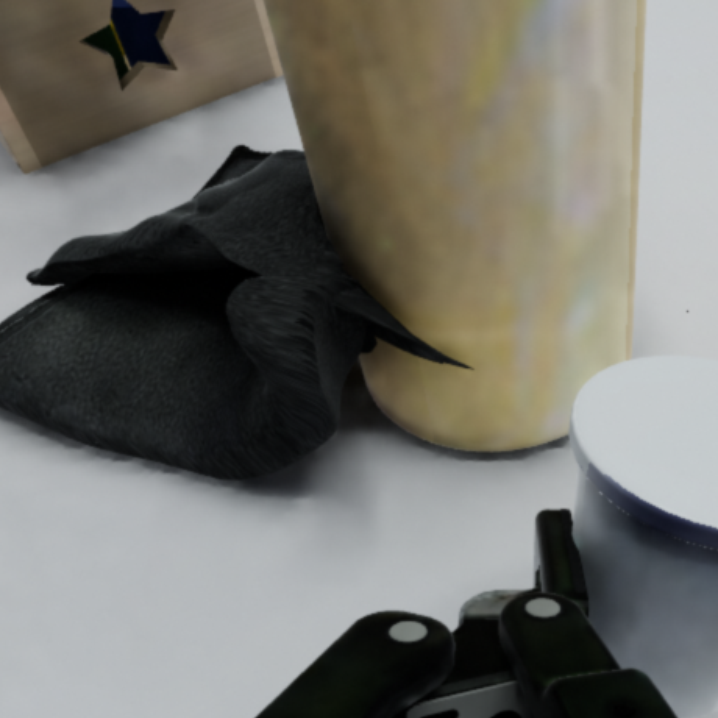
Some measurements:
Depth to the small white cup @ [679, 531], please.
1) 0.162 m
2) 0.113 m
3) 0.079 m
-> 2
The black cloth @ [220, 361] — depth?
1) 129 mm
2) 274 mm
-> 2
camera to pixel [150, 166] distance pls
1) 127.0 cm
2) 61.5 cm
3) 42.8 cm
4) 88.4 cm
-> 3
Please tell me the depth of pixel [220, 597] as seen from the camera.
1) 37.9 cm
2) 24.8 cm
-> 2
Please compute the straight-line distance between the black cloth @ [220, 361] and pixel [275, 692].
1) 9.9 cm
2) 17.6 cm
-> 1
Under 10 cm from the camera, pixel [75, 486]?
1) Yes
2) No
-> 2
